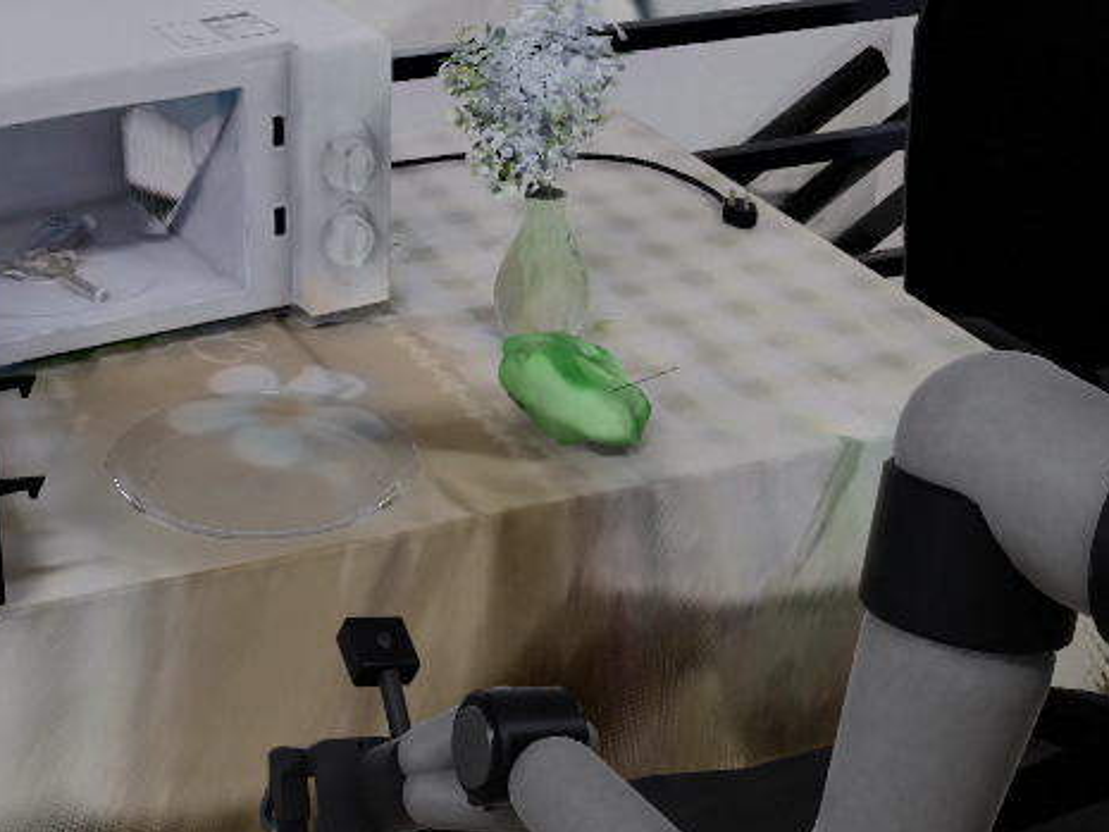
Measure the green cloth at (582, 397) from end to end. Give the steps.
Physical size: about 13.5 cm
Edges: (519, 334), (631, 446)
Size in pixels = sqrt((631 - 519)^2 + (446 - 334)^2) = 158 px
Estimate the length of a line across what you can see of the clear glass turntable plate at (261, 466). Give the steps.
Physical size: about 24.5 cm
Edges: (105, 464), (419, 464)
Size in pixels = 419 - 105 = 314 px
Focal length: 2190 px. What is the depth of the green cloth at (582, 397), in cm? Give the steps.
Distance from the camera = focal length * physical size / size in pixels = 2190 * 13.5 / 158 = 187.1 cm
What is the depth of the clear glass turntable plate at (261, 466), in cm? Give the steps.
Distance from the camera = focal length * physical size / size in pixels = 2190 * 24.5 / 314 = 170.9 cm
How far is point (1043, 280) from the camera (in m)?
2.394
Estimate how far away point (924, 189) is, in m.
2.310
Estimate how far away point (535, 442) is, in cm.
177.8
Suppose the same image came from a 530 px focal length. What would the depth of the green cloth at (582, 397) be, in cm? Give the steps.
Distance from the camera = focal length * physical size / size in pixels = 530 * 13.5 / 158 = 45.3 cm
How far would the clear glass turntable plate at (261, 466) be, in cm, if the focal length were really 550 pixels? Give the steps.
Distance from the camera = focal length * physical size / size in pixels = 550 * 24.5 / 314 = 42.9 cm
